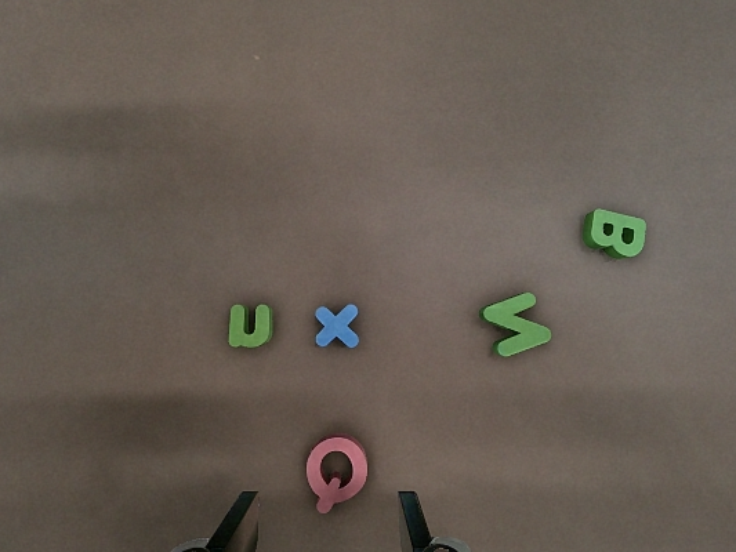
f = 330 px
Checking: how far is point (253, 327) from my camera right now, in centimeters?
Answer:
Close to 19cm.
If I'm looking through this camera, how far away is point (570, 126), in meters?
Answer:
The camera is 0.22m from point (570, 126).
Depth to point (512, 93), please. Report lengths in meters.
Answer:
Close to 0.22m.
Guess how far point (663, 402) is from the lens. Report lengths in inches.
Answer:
8in, roughly.
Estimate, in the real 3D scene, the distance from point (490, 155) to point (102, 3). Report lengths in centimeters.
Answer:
Looks like 29cm.
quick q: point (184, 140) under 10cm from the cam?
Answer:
No
